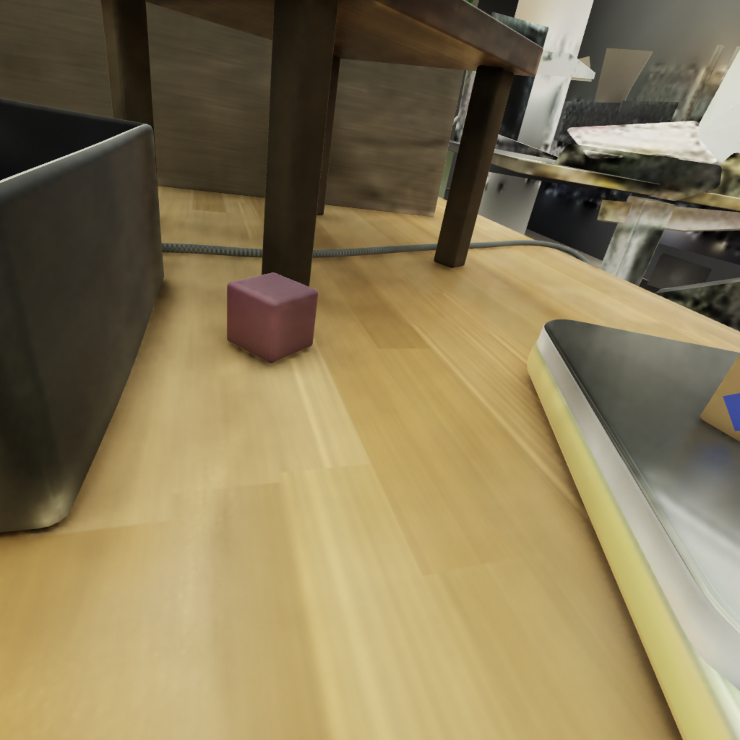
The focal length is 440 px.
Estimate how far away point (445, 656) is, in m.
0.09
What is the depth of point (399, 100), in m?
0.46
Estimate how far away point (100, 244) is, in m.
0.12
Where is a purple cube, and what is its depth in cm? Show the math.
Position in the image: (264, 319)
Opposite edges: (226, 317), (315, 317)
Size in pixels = 315 - 226 = 89 px
Real size ≈ 3.4 cm
Depth = focal length * real size / size in pixels = 440 * 3.4 / 89 = 16.8 cm
